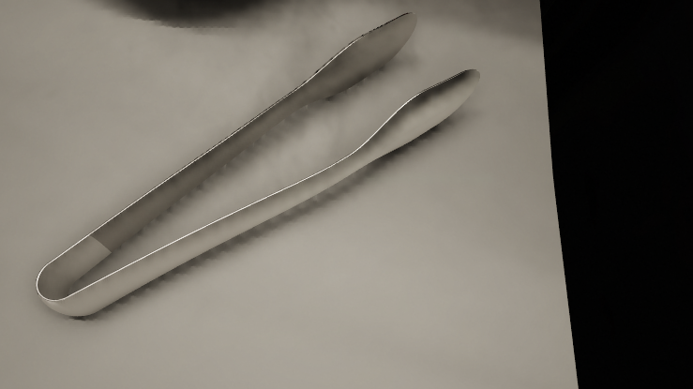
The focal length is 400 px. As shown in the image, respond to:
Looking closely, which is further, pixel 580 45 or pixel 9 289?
pixel 580 45

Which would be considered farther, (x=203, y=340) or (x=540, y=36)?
(x=540, y=36)

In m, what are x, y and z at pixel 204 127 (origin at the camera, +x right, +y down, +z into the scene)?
(-0.076, -0.036, 0.216)

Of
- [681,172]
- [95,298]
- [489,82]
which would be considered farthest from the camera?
[489,82]

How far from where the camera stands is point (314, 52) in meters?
0.250

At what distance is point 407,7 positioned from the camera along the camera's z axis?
0.915 ft

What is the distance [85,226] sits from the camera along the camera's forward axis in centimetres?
18.5

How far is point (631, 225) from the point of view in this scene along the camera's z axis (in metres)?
0.232

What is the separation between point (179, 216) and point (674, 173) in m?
0.255

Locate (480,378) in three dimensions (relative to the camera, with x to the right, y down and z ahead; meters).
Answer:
(0.060, 0.082, 0.180)

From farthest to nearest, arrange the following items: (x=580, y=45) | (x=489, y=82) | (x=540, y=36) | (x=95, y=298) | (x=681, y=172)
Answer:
(x=580, y=45) > (x=540, y=36) > (x=489, y=82) > (x=681, y=172) > (x=95, y=298)

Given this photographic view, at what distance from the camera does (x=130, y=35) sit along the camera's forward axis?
0.236 m

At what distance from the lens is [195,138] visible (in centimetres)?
21.2

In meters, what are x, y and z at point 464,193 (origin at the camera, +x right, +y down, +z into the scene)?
(0.065, 0.000, 0.220)

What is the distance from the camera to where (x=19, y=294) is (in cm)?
16.9

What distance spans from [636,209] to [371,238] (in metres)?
0.158

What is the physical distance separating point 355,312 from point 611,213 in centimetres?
17.9

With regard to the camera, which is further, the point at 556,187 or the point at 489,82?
the point at 556,187

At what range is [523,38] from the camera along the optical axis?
281 mm

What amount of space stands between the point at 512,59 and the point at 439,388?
21.2 cm

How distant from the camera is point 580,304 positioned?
10.32 inches

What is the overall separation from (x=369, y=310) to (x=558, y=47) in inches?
11.15

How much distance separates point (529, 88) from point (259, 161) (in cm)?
18.0
